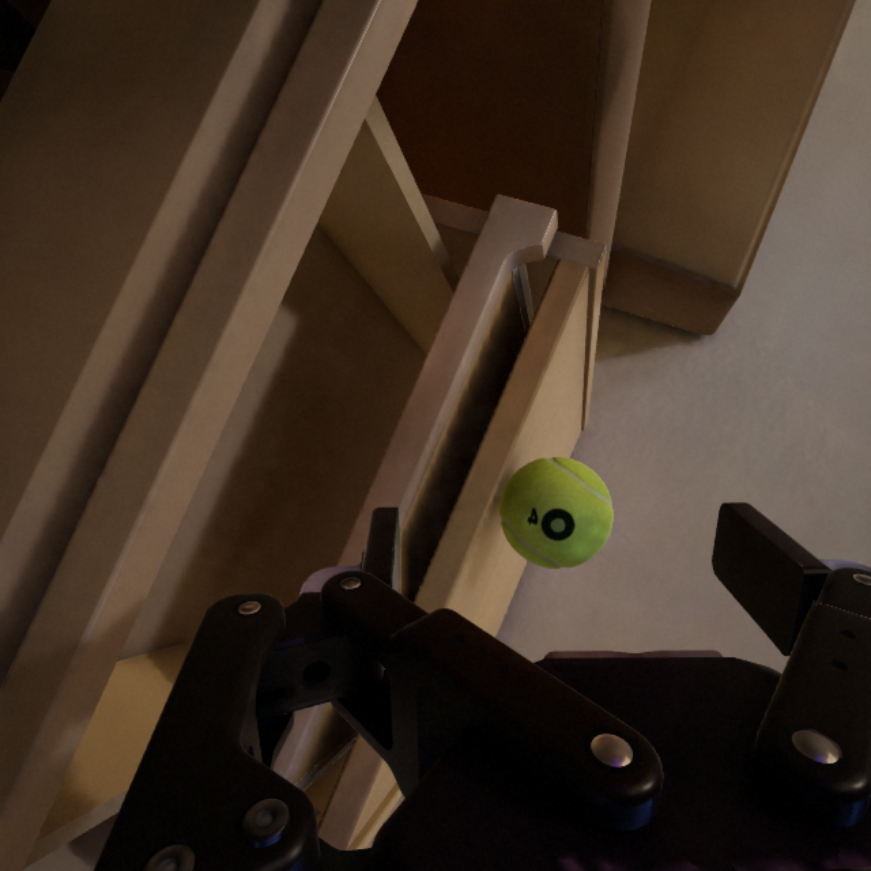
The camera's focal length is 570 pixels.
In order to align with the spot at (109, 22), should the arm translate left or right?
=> Left!
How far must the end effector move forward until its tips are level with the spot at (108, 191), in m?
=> That'd be 0.051 m.
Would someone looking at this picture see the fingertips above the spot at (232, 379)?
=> No.
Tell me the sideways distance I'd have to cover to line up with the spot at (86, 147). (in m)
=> Estimate: 0.153 m to the left.
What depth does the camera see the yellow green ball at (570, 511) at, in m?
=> About 0.312 m.
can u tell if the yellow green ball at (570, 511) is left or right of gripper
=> right
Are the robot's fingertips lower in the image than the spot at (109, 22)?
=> Yes.
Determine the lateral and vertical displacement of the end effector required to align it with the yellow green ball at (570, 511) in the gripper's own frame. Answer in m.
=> The in-plane displacement from the gripper axis to the yellow green ball at (570, 511) amounts to 0.041 m to the right and 0.060 m down.
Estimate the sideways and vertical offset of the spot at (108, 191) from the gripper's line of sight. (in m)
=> Shift 0.142 m to the left and 0.094 m up.
